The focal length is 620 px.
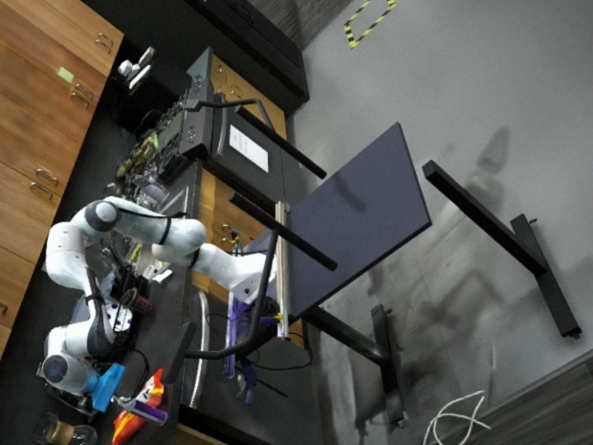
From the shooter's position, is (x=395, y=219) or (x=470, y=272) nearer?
(x=395, y=219)

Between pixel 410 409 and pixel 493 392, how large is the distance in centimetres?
37.4

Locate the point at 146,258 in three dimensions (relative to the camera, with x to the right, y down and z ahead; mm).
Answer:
(-786, 191, 3243)

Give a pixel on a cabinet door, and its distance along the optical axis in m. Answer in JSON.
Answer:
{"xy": [32, 134], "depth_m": 2.978}

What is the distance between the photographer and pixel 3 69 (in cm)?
312.2

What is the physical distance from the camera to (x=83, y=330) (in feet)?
5.577

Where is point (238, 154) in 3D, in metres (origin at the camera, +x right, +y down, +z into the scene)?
(-0.339, -0.398, 3.615)

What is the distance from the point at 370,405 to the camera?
104.67 inches

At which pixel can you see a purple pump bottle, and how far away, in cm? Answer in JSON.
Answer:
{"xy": [136, 406], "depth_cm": 204.7}

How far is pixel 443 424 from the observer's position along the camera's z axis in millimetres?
2332

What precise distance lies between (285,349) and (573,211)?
1361 mm

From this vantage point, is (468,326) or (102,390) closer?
(102,390)

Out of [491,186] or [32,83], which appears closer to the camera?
[491,186]

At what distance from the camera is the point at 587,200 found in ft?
7.809

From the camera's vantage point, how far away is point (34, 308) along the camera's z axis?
2.745 metres

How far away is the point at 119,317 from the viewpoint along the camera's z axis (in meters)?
2.706

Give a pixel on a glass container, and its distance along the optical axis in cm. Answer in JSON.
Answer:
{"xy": [86, 441], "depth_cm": 237.7}

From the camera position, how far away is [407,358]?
8.666 ft

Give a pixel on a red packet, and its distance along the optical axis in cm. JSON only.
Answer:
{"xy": [122, 430], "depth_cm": 221.3}

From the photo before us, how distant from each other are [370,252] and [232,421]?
885 mm

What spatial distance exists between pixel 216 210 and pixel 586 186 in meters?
1.741
